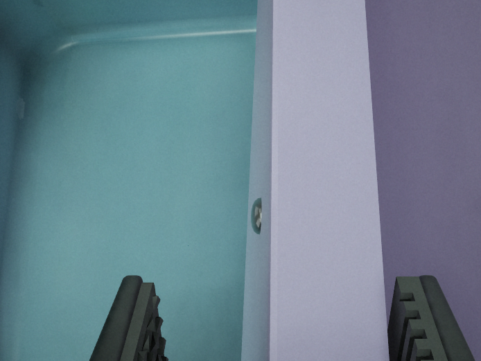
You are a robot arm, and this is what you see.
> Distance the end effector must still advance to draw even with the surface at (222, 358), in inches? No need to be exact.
roughly 6 in
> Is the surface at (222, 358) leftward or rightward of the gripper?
left
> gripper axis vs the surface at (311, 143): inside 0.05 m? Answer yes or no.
yes
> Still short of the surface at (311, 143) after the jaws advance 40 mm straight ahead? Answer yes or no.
no
